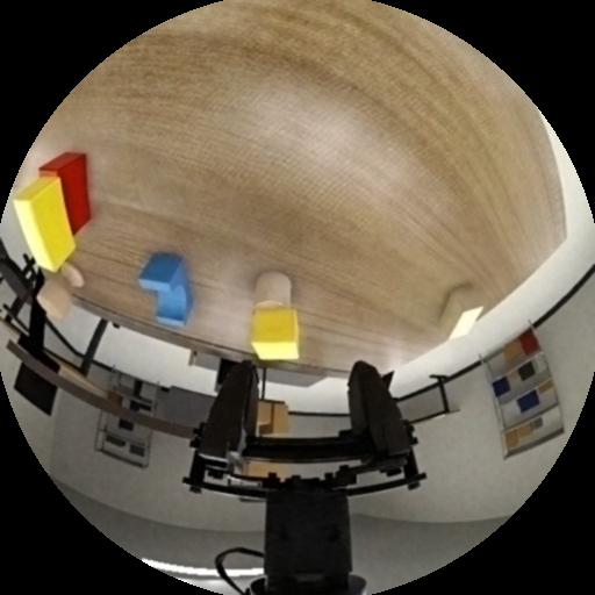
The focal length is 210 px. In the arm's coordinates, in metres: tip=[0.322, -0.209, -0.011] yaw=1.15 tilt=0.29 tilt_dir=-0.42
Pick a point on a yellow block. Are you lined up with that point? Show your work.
Yellow block: pixel (269, 324)
Where the gripper would land: (301, 267)
Gap right in the image ≈ -0.023 m
Gap up in the image ≈ -0.012 m
Image right, in the arm's axes = (cos(yaw), sin(yaw)) = (cos(1.15), sin(1.15)) = (0.408, 0.913)
Image up, in the arm's axes = (-sin(yaw), cos(yaw)) = (-0.913, 0.408)
Move = gap right × image right + gap up × image up = -0.023 × (0.408, 0.913) + (-0.012) × (-0.913, 0.408) = (0.002, -0.026) m
New position = tip + move = (0.322, -0.209) + (0.002, -0.026) = (0.324, -0.235) m
Length of the move = √(0.002² + (-0.026)²) = 0.026 m
Lined up (within 0.02 m)? 0.026 ≥ 0.02, so no
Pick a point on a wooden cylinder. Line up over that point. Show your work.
Wooden cylinder: pixel (276, 292)
Where the gripper would land: (301, 267)
Gap right in the image ≈ -0.019 m
Gap up in the image ≈ -0.005 m
Image right, in the arm's axes = (cos(yaw), sin(yaw)) = (cos(1.15), sin(1.15)) = (0.408, 0.913)
Image up, in the arm's axes = (-sin(yaw), cos(yaw)) = (-0.913, 0.408)
Move = gap right × image right + gap up × image up = -0.019 × (0.408, 0.913) + (-0.005) × (-0.913, 0.408) = (-0.003, -0.019) m
New position = tip + move = (0.322, -0.209) + (-0.003, -0.019) = (0.319, -0.228) m
Length of the move = √((-0.003)² + (-0.019)²) = 0.019 m
Lined up before moving (within 0.02 m)? 0.019 < 0.02, so yes
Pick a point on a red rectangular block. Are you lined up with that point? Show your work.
Red rectangular block: pixel (79, 219)
Where the gripper would land: (301, 267)
Gap right in the image ≈ -0.174 m
Gap up in the image ≈ 0.079 m
Image right, in the arm's axes = (cos(yaw), sin(yaw)) = (cos(1.15), sin(1.15)) = (0.408, 0.913)
Image up, in the arm's axes = (-sin(yaw), cos(yaw)) = (-0.913, 0.408)
Move = gap right × image right + gap up × image up = -0.174 × (0.408, 0.913) + 0.079 × (-0.913, 0.408) = (-0.143, -0.127) m
New position = tip + move = (0.322, -0.209) + (-0.143, -0.127) = (0.179, -0.336) m
Length of the move = √((-0.143)² + (-0.127)²) = 0.191 m
Lined up (within 0.02 m)? 0.191 ≥ 0.02, so no
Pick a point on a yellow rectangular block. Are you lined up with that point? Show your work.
Yellow rectangular block: pixel (63, 249)
Where the gripper would land: (301, 267)
Gap right in the image ≈ -0.171 m
Gap up in the image ≈ 0.070 m
Image right, in the arm's axes = (cos(yaw), sin(yaw)) = (cos(1.15), sin(1.15)) = (0.408, 0.913)
Image up, in the arm's axes = (-sin(yaw), cos(yaw)) = (-0.913, 0.408)
Move = gap right × image right + gap up × image up = -0.171 × (0.408, 0.913) + 0.070 × (-0.913, 0.408) = (-0.134, -0.128) m
New position = tip + move = (0.322, -0.209) + (-0.134, -0.128) = (0.188, -0.337) m
Length of the move = √((-0.134)² + (-0.128)²) = 0.185 m
Lined up (within 0.02 m)? 0.185 ≥ 0.02, so no
